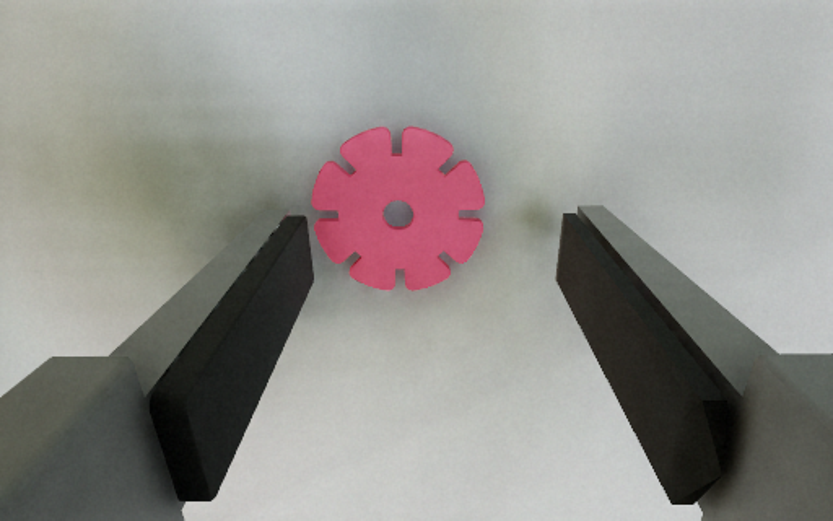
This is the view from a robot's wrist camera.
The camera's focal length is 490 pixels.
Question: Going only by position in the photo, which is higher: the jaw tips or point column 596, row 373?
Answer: The jaw tips are higher in the photo.

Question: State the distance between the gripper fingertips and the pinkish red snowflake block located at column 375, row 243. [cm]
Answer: The fingertips are 1.6 cm from the pinkish red snowflake block located at column 375, row 243.

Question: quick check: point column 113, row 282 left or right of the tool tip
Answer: Going by the photo, left.

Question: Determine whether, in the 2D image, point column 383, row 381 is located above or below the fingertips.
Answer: Point column 383, row 381 appears below the fingertips in the 2D image.

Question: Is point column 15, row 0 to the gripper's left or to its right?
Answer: Left, as far as I can tell.

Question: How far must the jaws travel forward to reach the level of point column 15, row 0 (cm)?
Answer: 1.3 cm or so.

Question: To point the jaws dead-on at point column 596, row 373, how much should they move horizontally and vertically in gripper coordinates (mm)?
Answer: The in-plane displacement from the gripper axis to point column 596, row 373 amounts to 37 mm to the right and 37 mm down.

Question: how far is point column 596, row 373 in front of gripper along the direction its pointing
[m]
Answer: Roughly 0.014 m.

